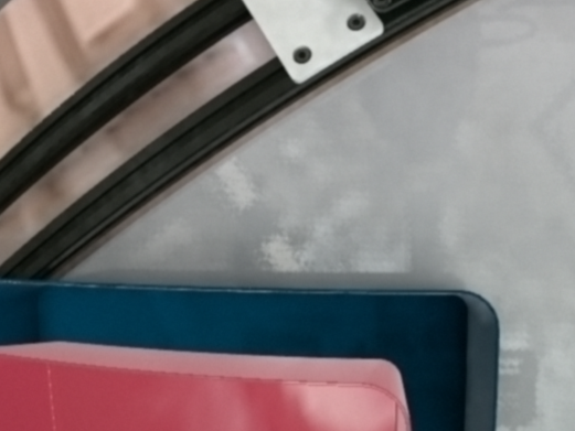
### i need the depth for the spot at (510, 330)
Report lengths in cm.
Around 25.0 centimetres.

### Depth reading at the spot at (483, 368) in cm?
20.7 centimetres or so.

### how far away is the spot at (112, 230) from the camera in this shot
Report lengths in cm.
Somewhere near 30.7 centimetres.

